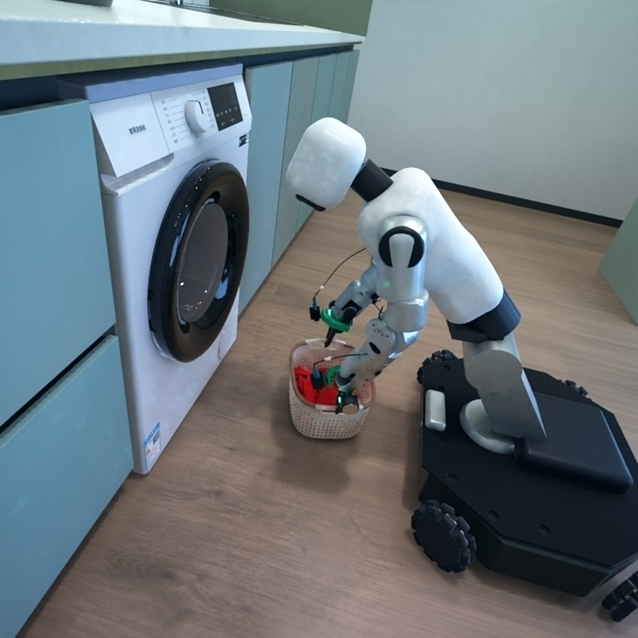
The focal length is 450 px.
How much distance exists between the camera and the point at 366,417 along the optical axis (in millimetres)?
1353

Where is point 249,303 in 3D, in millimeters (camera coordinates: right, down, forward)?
(-275, -60, 1765)

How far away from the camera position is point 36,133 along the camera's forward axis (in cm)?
51.6

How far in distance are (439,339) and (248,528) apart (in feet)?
3.479

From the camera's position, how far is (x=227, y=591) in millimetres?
898

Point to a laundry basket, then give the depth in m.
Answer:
(368, 395), 1.278 m

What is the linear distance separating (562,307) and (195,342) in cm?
184.6

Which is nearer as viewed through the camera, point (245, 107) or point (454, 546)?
point (454, 546)

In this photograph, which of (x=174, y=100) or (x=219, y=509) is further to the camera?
(x=219, y=509)

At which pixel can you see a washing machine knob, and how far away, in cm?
[195, 123], 85.0 cm

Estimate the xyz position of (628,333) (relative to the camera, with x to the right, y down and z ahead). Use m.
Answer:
(1.424, 0.067, 2.047)

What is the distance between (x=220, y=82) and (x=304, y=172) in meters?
0.345

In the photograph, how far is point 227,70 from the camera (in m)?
1.011

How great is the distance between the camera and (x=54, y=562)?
78.3 cm

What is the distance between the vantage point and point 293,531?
102.3 cm

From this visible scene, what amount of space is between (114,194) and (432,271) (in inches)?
22.69

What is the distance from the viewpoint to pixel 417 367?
1.594 meters

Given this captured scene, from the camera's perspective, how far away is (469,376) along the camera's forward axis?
101.0 cm

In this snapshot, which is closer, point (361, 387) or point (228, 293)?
point (361, 387)
